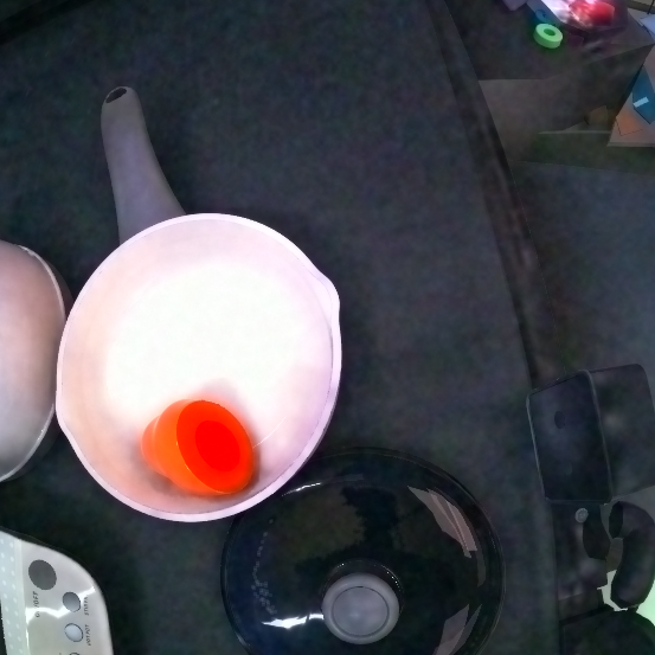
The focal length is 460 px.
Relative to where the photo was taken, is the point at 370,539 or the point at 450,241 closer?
the point at 370,539

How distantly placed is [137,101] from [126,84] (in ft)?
0.246

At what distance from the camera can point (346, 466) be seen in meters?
0.168

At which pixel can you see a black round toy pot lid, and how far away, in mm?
[396, 590], 150 mm

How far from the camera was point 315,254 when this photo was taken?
0.659 feet

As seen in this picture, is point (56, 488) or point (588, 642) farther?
point (56, 488)

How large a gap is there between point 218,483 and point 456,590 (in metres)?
0.096

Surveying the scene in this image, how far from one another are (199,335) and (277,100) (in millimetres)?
131

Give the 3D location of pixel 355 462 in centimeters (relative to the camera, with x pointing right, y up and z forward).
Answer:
(1.0, -5.1, 16.8)

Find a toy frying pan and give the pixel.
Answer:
[177,338]

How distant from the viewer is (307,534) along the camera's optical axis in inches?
6.30

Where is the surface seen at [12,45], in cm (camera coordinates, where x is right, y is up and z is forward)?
(-27.4, 24.1, 28.3)

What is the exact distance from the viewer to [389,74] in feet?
0.734

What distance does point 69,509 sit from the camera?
7.27 inches

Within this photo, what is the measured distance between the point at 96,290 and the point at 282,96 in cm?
13.7

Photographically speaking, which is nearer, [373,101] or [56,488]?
[56,488]

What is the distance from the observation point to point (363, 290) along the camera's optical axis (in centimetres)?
19.5

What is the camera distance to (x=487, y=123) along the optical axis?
0.211m

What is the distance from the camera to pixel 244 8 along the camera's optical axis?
25.1 centimetres
